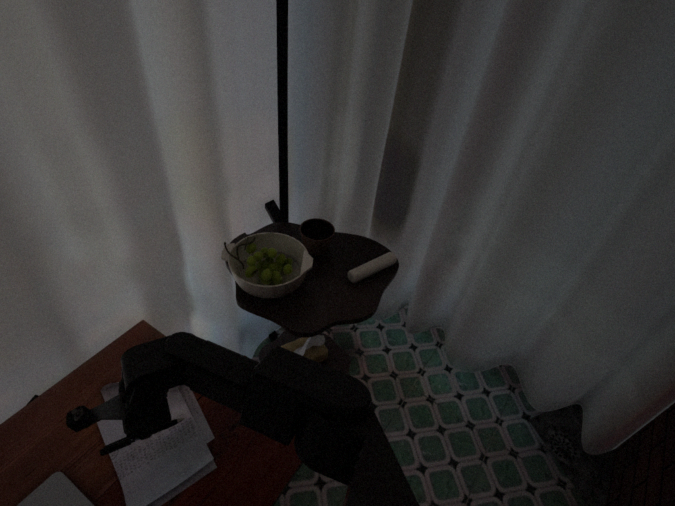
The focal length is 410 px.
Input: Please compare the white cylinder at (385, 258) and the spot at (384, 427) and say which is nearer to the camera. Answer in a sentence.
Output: It's the white cylinder at (385, 258).
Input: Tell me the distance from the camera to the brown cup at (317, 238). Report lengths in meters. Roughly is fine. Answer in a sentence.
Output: It's about 0.95 metres away.
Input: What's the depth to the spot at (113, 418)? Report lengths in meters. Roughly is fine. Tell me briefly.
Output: Somewhere near 0.63 metres.
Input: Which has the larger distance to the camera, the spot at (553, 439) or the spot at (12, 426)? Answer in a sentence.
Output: That would be the spot at (553, 439).
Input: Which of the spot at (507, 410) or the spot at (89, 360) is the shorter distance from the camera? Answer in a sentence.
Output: The spot at (89, 360) is closer to the camera.
